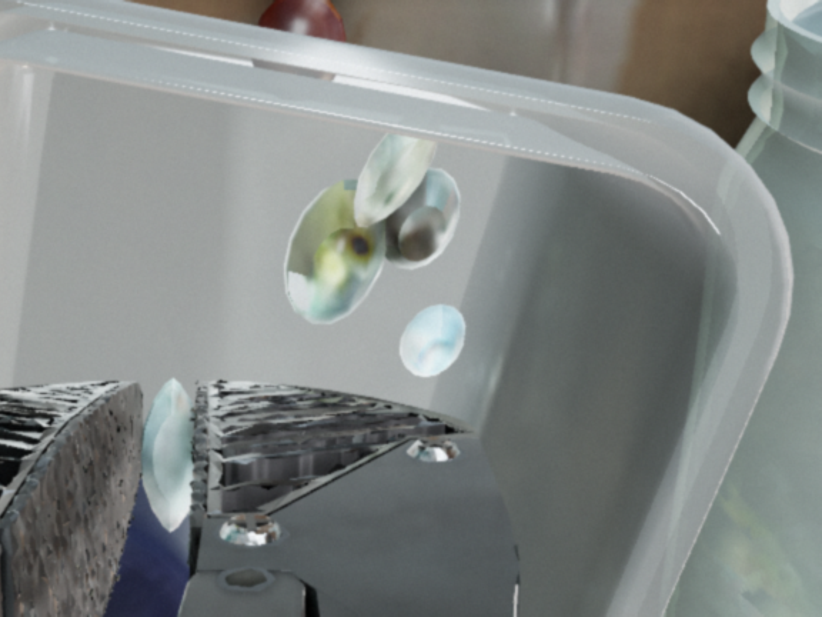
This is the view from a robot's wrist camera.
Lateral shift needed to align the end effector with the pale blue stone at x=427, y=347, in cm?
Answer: It comes to 3.7 centimetres to the right.
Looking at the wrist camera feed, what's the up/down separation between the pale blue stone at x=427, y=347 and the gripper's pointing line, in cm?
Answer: 0.1 centimetres up in the wrist view.
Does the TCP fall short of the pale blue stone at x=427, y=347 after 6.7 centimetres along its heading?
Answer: No.
